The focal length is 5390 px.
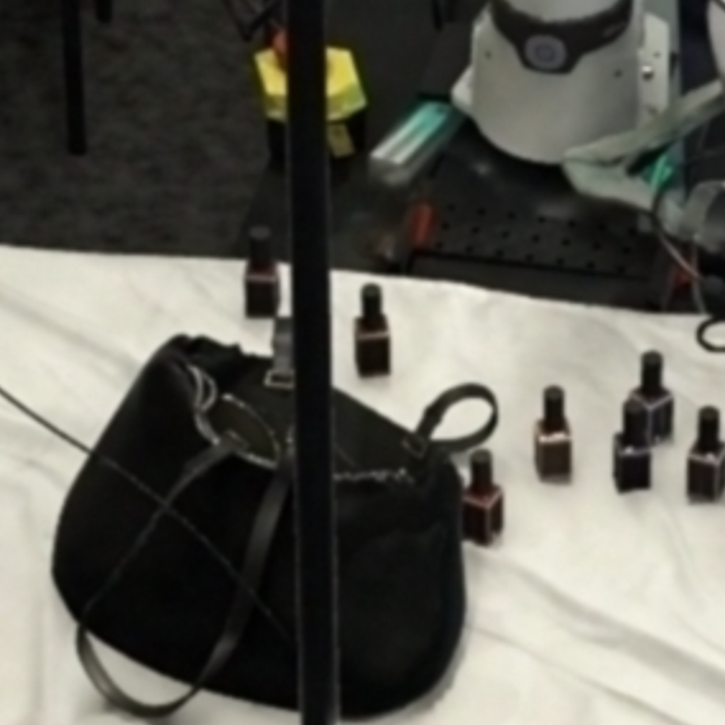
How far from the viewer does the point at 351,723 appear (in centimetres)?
400.1

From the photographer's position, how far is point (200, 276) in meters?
4.409

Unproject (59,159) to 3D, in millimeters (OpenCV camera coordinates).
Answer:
(-327, -220, 5834)

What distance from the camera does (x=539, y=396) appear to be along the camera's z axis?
14.077ft

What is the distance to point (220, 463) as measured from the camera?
3.960 meters

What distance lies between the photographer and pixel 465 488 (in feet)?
13.572

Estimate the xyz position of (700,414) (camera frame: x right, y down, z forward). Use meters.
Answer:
(0.260, 0.040, 4.143)

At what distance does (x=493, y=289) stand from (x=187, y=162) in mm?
1354

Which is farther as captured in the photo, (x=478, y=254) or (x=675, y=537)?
(x=478, y=254)

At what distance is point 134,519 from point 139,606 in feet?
0.217

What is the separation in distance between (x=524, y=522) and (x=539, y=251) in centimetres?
43.2

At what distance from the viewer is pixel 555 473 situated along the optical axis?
4.203 m

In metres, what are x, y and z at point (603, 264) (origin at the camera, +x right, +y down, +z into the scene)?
(0.203, -0.083, 4.533)

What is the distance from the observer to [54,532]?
4170 millimetres

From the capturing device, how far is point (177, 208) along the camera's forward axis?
18.925 ft

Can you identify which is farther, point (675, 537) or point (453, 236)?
point (453, 236)

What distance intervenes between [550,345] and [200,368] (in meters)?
0.357

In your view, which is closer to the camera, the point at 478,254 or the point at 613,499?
the point at 613,499

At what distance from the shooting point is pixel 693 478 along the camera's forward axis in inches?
164.39

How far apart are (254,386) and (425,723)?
315 millimetres

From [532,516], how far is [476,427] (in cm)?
11.5
